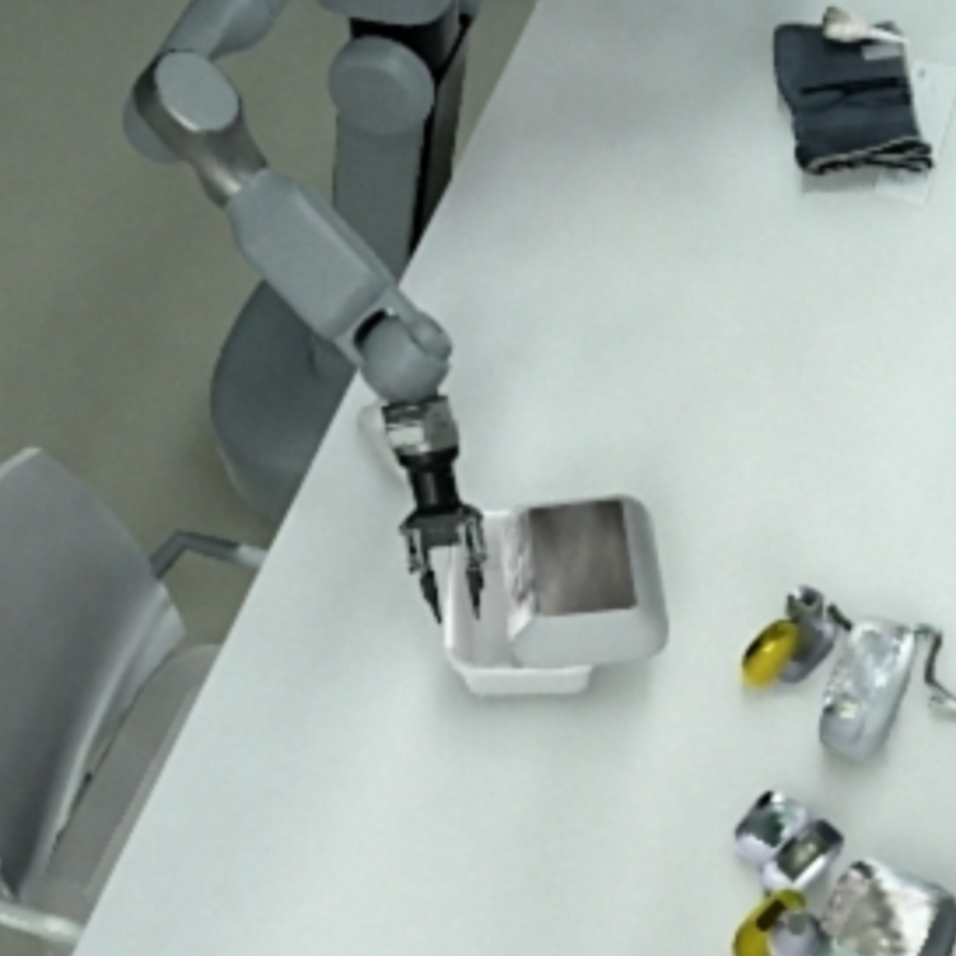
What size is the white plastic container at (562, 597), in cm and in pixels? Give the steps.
Actual size ≈ 17.4 cm
Edges: (504, 589), (661, 573)
Apparent size = √((661 - 504)² + (589 - 573)²) = 158 px
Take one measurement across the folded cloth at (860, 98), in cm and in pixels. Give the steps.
Actual size ≈ 18.0 cm
Edges: (785, 98), (913, 98)
Apparent size = 913 - 785 = 128 px
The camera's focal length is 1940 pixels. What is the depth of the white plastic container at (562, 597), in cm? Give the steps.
Distance from the camera = focal length · actual size / apparent size = 1940 · 17.4 / 158 = 213.6 cm
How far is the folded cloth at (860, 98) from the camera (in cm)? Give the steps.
Distance from the camera = focal length · actual size / apparent size = 1940 · 18.0 / 128 = 272.8 cm
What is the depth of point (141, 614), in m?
2.429
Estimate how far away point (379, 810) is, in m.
2.111
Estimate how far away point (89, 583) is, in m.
2.323
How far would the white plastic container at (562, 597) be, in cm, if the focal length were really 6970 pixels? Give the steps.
Distance from the camera = focal length · actual size / apparent size = 6970 · 17.4 / 158 = 767.6 cm
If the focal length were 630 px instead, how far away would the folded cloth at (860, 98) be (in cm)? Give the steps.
Distance from the camera = focal length · actual size / apparent size = 630 · 18.0 / 128 = 88.6 cm
